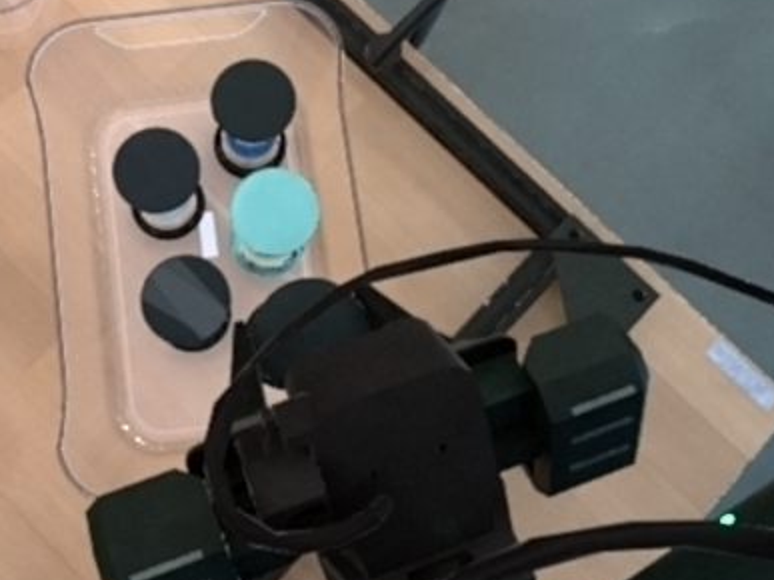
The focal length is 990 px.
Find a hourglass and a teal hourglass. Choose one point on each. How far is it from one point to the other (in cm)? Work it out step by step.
Hourglass: at (263, 111), depth ≈ 52.6 cm
Teal hourglass: at (271, 229), depth ≈ 51.1 cm
Offset across the image ≈ 6.2 cm
Depth offset = 52.6 - 51.1 = 1.5 cm
Total distance = sqrt(offset across the image^2 + depth offset^2) = sqrt(6.2^2 + 1.5^2) = 6.4 cm
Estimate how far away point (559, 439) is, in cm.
32.1
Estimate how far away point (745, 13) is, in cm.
149.8
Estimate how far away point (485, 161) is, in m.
0.618
